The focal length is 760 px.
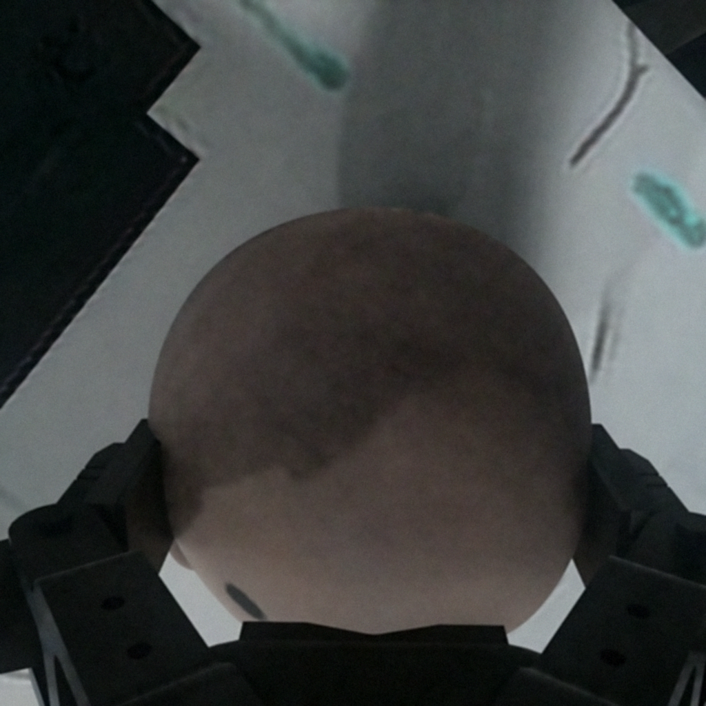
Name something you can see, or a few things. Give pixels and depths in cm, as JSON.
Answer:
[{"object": "round toy", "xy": [354, 483], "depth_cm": 11.9}]

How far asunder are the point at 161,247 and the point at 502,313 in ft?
0.394

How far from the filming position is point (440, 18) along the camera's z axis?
19.7 cm

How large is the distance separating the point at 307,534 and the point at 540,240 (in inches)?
4.87

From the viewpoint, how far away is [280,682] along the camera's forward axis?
8.0 centimetres

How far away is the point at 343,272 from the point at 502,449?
0.127 feet

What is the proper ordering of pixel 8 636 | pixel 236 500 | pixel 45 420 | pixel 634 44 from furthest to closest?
pixel 45 420 → pixel 634 44 → pixel 236 500 → pixel 8 636

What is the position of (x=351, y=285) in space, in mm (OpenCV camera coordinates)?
(0, -11, 126)

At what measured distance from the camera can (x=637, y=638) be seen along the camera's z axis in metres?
0.078

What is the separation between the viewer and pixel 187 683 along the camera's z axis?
68mm

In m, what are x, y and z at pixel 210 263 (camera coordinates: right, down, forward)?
(-0.040, -0.025, 0.216)

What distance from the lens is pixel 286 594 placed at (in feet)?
0.420

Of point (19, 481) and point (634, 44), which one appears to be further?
point (19, 481)

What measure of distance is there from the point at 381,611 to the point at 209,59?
0.147 metres

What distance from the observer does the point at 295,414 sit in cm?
12.1

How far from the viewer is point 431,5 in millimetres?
196

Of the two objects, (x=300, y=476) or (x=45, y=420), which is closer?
(x=300, y=476)

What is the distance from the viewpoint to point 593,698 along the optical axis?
0.067 metres
